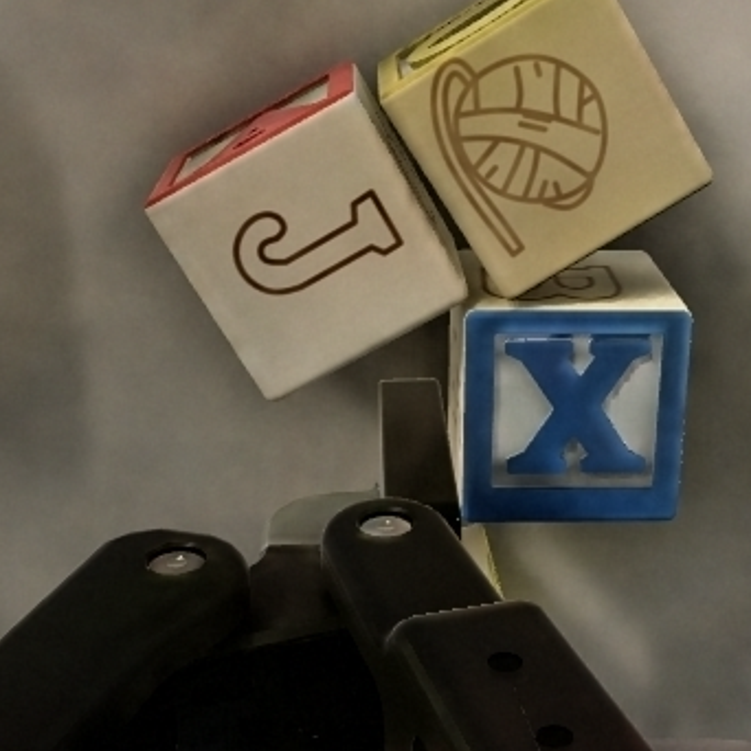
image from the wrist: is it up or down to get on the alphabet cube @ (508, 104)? up
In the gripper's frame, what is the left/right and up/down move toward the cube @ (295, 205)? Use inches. 1.5 in left, then 1.2 in up
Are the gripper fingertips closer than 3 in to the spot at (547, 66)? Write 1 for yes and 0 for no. 1
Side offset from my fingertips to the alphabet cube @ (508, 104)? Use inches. 0.4 in left
